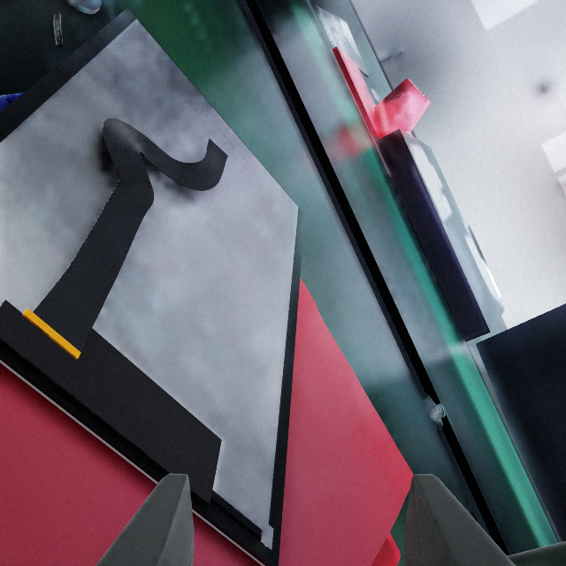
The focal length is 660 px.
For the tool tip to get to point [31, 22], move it 14.4 centimetres to the left, 1.2 centimetres up and 33.0 centimetres forward.
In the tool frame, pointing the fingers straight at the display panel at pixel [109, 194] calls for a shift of 6.2 centimetres to the left and 1.4 centimetres down.
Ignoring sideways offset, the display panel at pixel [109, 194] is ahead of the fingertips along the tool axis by 14.6 centimetres.
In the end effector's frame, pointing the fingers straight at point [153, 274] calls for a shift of 4.6 centimetres to the left and 3.7 centimetres down.
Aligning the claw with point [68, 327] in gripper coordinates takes 5.9 centimetres to the left and 2.5 centimetres down.
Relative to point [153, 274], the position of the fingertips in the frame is lower.
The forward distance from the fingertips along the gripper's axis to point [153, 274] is 12.9 centimetres.
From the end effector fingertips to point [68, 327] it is 10.3 centimetres.
